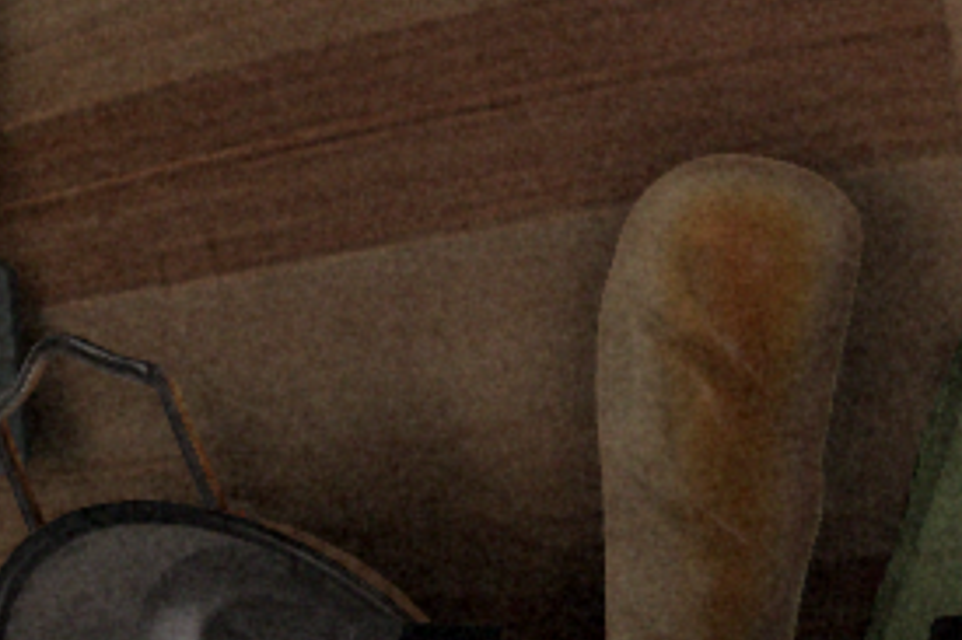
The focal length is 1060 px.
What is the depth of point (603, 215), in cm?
15.0
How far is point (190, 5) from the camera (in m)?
0.150
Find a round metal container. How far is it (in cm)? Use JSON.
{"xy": [197, 603], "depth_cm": 17.5}
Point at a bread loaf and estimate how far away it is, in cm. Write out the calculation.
Pixel: (757, 382)
Opposite edges: (602, 463), (821, 496)
Size in the image = √((821 - 602)² + (496 - 463)²) = 221 px
True size ≈ 2.9 cm
Depth = focal length · true size / size in the image = 1060 · 2.9 / 221 = 13.9 cm
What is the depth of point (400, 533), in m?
0.167
